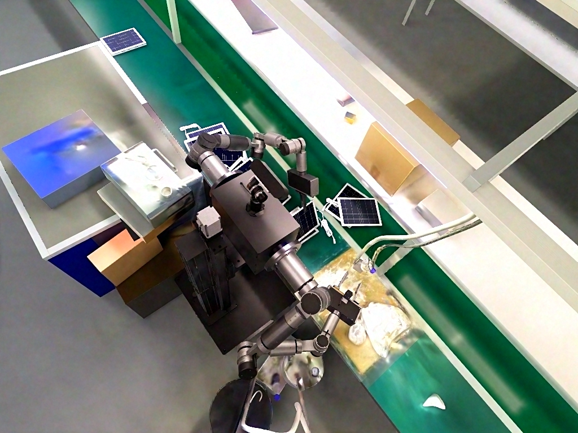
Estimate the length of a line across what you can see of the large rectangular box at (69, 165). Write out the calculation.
Real size ≈ 38.1 cm
Opposite edges: (46, 125), (84, 189)
Apparent size = √((84 − 46)² + (189 − 125)²) = 74 px
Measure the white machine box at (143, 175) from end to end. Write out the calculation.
Real size ≈ 38.7 cm
Opposite edges: (122, 152), (178, 212)
Apparent size = √((178 − 122)² + (212 − 152)²) = 82 px
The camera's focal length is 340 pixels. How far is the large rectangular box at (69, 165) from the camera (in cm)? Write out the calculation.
Distance from the camera = focal length × real size ÷ apparent size = 340 × 38.1 ÷ 74 = 175.1 cm
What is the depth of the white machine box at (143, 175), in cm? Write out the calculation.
Distance from the camera = focal length × real size ÷ apparent size = 340 × 38.7 ÷ 82 = 160.5 cm
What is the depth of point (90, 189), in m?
1.69
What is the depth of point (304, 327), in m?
2.21
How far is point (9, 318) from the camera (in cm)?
201.9
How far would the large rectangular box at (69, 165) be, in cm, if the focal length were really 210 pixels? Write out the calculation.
Distance from the camera = focal length × real size ÷ apparent size = 210 × 38.1 ÷ 74 = 108.1 cm
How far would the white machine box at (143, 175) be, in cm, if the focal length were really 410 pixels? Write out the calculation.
Distance from the camera = focal length × real size ÷ apparent size = 410 × 38.7 ÷ 82 = 193.5 cm
